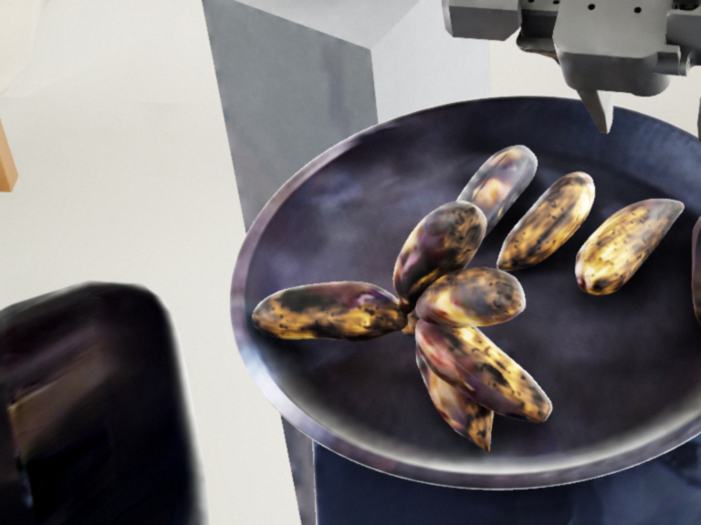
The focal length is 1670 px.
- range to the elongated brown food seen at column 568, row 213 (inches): 35.8
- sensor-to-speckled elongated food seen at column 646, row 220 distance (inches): 35.2
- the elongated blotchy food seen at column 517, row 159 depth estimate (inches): 37.2
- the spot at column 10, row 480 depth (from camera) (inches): 43.4
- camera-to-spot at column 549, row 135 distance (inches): 38.9
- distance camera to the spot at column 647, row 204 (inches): 35.5
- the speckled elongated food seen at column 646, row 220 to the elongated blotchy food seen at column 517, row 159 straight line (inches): 3.5
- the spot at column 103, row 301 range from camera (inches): 43.5
